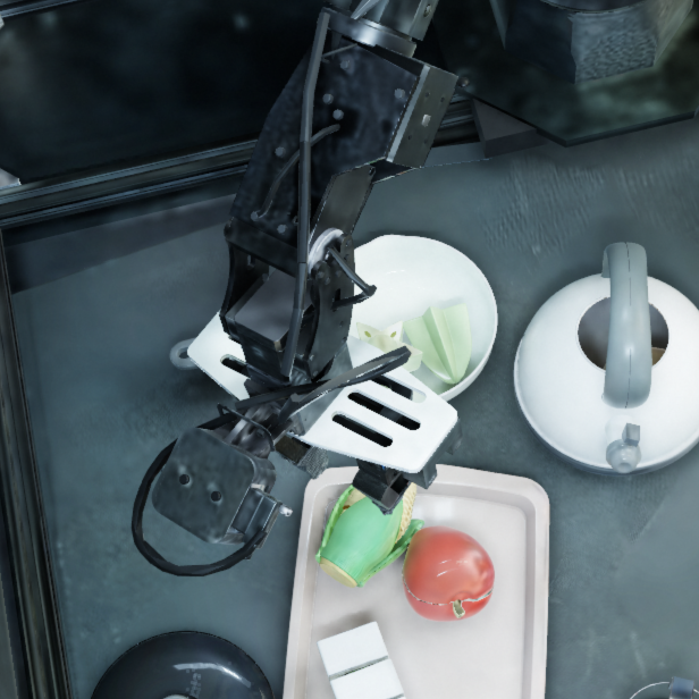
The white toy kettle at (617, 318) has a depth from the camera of 971 mm.
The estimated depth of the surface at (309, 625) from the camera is 1032 mm.
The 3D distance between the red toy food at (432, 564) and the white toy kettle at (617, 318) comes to 174 mm.
